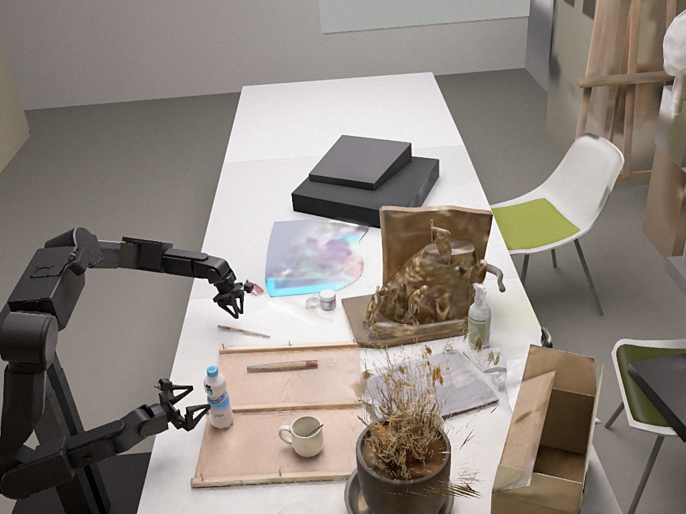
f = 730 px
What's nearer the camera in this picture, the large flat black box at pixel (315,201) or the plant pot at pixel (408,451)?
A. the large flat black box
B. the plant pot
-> B
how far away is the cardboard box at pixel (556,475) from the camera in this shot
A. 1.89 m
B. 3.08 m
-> A
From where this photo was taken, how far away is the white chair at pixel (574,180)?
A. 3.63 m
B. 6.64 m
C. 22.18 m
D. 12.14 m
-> A
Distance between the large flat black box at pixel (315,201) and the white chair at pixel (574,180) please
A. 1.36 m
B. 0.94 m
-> A
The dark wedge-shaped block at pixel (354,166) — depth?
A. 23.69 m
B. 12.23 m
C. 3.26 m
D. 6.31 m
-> C
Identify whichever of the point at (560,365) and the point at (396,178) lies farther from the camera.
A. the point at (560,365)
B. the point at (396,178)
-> B
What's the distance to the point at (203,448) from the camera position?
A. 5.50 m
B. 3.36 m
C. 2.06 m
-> C
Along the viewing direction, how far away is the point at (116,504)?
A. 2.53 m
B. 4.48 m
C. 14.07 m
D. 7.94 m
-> A
